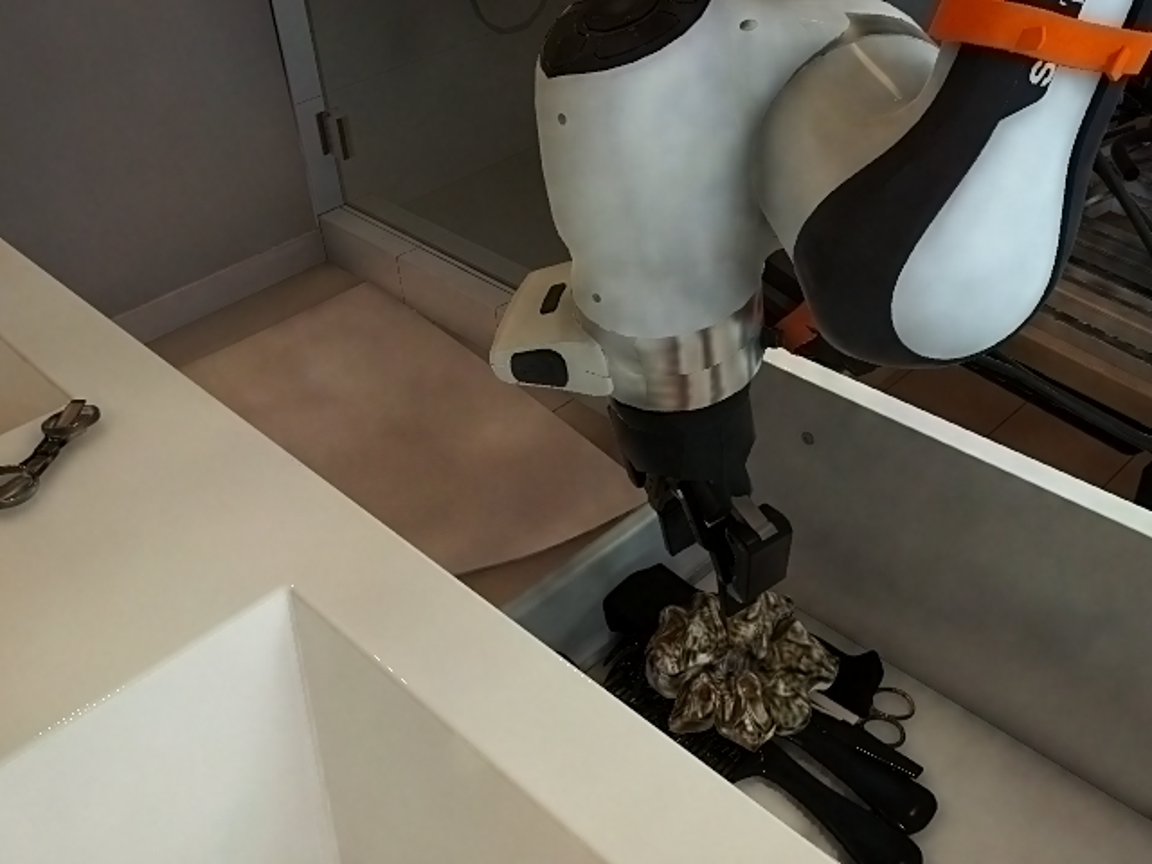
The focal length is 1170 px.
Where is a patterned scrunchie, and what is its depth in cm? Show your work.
Position in the image: (702, 638)
Endpoints: (708, 592), (772, 735)
Size in the image = sqrt((772 - 708)^2 + (735 - 592)^2) = 157 px
True size: about 9.1 cm
Depth = focal length * true size / size in the image = 1170 * 9.1 / 157 = 67.8 cm
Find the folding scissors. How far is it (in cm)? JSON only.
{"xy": [26, 468], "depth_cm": 53.4}
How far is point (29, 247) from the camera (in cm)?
210.8
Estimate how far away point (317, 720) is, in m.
0.468
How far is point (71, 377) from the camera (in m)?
0.605
